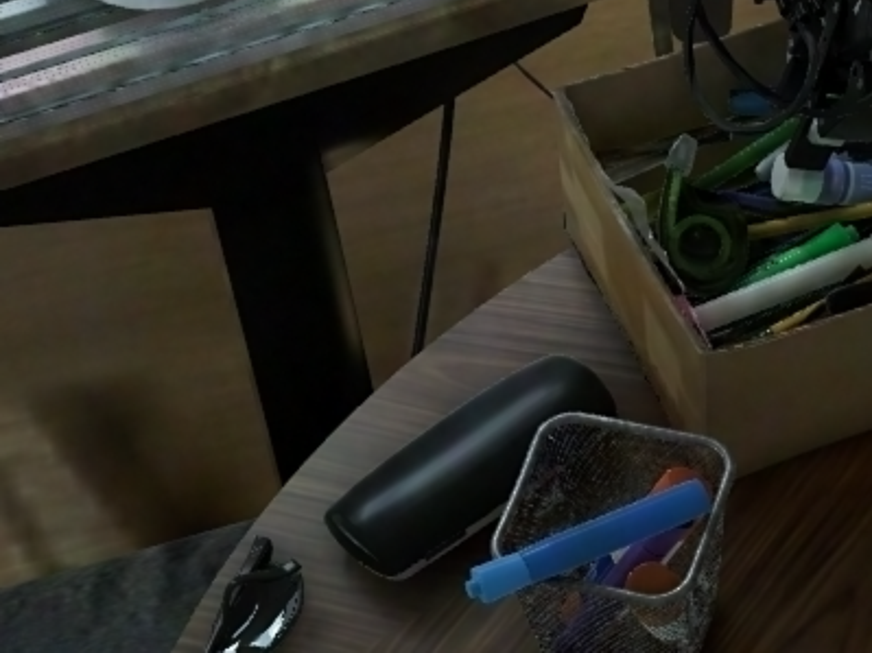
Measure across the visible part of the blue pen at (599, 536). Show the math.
Physical span ≈ 9.2 cm
Edges: (527, 567), (706, 493)
Span in pixels = √((706 − 527)² + (567 − 493)²) = 194 px
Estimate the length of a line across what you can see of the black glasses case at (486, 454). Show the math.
Physical span ≈ 15.9 cm
Edges: (349, 553), (598, 375)
Span in pixels = √((598 − 349)² + (553 − 375)²) = 306 px
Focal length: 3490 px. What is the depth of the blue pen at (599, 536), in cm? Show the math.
Depth = focal length × physical span ÷ span in pixels = 3490 × 9.2 ÷ 194 = 165.5 cm
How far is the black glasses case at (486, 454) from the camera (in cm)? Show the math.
Depth = focal length × physical span ÷ span in pixels = 3490 × 15.9 ÷ 306 = 181.3 cm
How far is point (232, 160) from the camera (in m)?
2.348
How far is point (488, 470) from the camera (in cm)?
174.4
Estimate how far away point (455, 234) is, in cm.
322.0
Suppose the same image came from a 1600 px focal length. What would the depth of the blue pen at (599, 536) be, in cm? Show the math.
Depth = focal length × physical span ÷ span in pixels = 1600 × 9.2 ÷ 194 = 75.9 cm
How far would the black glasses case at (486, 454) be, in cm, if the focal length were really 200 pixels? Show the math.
Depth = focal length × physical span ÷ span in pixels = 200 × 15.9 ÷ 306 = 10.4 cm
